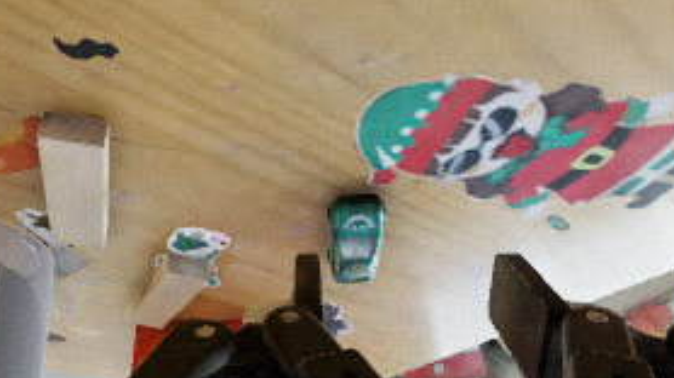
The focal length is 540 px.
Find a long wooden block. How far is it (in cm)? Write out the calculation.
Position in the image: (76, 158)
Edges: (44, 179), (108, 179)
Span in pixels = 108 - 44 = 64 px
Actual span ≈ 2.6 cm
Depth = focal length · actual span / span in pixels = 540 · 2.6 / 64 = 21.9 cm
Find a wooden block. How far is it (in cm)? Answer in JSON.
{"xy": [168, 299], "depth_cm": 32.3}
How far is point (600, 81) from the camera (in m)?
0.207
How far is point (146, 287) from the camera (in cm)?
32.4
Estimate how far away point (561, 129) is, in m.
0.228
